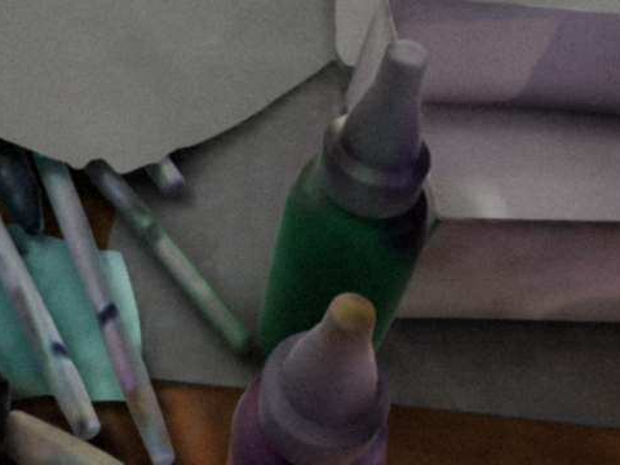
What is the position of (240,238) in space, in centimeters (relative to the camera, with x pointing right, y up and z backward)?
(-2.4, -0.2, -24.7)

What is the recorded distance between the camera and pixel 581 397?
9.08 inches

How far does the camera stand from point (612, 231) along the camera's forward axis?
0.656 ft

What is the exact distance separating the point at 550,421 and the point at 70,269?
0.158 meters

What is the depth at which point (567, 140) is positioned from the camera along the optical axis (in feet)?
0.994

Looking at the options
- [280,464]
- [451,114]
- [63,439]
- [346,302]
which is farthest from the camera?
[451,114]

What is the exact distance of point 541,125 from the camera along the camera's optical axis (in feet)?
1.005

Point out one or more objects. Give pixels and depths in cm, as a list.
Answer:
- green pencil [208, 293]: 22.0 cm
- white pen [62, 200]: 23.3 cm

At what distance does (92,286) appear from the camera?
0.216 meters

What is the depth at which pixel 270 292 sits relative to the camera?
19.8cm

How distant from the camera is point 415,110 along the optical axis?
0.490 feet

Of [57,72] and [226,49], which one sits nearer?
[57,72]

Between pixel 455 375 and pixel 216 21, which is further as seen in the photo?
pixel 216 21

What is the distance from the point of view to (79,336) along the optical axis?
21.3 centimetres

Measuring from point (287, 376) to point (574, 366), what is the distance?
143mm

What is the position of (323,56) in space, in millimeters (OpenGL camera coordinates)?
(6, 78, -318)

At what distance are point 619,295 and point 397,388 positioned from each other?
0.078 meters
